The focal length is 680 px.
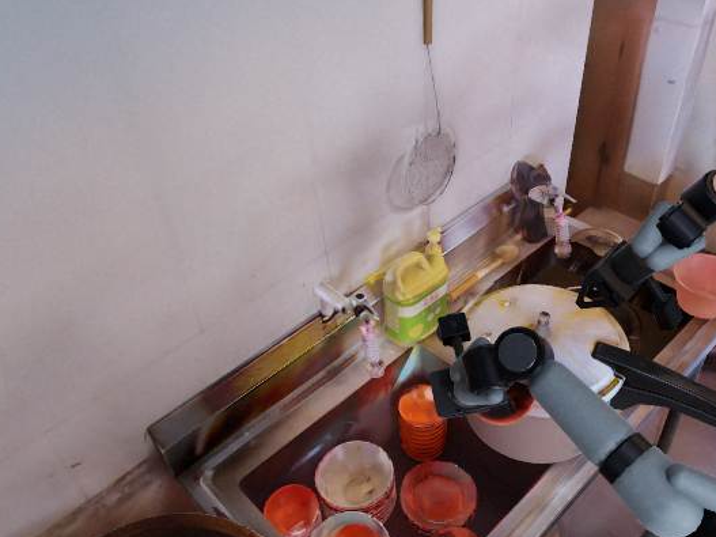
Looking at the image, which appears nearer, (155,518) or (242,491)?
(155,518)

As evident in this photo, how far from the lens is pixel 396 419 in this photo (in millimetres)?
1638

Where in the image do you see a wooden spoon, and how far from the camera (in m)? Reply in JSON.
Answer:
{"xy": [503, 252], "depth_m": 1.746}

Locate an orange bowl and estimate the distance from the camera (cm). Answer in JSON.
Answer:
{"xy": [284, 506], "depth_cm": 140.2}

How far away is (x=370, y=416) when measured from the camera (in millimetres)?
1543

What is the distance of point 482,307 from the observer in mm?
1291

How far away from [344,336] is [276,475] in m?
0.320

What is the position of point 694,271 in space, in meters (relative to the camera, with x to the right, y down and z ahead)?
(0.793, 0.007, 1.571)

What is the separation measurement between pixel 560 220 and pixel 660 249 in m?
0.632

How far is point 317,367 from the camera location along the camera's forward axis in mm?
1468

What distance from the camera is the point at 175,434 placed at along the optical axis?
49.90 inches

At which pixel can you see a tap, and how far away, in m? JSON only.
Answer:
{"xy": [321, 288], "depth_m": 1.399}

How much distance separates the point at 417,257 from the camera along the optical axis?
1422mm

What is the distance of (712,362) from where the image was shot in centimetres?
236.7

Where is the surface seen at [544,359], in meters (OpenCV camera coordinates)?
(0.217, 0.106, 0.785)

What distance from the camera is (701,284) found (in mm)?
1580

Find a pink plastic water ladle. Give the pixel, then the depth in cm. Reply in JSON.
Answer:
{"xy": [697, 297], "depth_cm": 146.7}

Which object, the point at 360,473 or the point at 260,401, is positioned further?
the point at 360,473

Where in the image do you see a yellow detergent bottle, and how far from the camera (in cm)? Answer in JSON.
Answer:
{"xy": [413, 299], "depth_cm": 143.5}

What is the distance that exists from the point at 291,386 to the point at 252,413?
10.1cm

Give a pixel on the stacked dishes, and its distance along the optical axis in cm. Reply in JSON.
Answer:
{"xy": [363, 479], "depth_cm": 148.3}

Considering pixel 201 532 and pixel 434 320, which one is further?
pixel 434 320

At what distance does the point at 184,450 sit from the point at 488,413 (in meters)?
0.589
